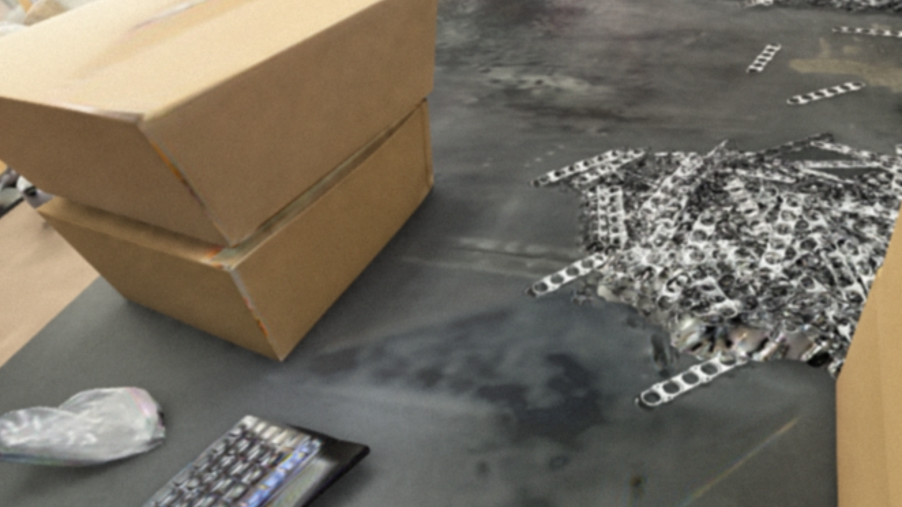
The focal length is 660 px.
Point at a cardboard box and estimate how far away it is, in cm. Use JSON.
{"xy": [314, 66], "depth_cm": 56.5}
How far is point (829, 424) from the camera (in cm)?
51.5
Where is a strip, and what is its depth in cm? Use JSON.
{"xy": [752, 206], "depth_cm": 64.6}
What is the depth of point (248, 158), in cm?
53.7
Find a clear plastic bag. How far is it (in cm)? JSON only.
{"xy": [51, 436], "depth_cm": 53.8}
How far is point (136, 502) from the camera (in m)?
0.53
